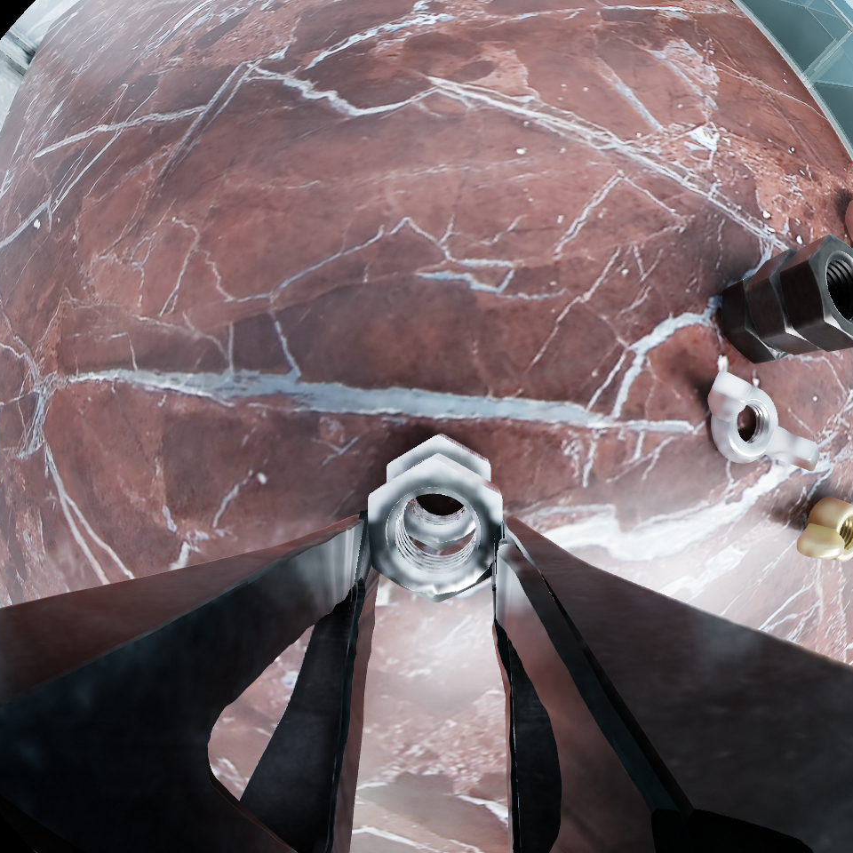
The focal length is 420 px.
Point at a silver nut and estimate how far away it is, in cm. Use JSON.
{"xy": [390, 540], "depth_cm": 7.1}
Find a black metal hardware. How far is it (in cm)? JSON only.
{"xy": [734, 309], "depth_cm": 9.6}
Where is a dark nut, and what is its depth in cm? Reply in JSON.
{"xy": [825, 325], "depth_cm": 6.6}
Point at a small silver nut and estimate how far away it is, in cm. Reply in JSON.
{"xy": [725, 399], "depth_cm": 8.9}
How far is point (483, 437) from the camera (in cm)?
10.5
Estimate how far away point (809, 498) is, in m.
0.106
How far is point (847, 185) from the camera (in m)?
0.103
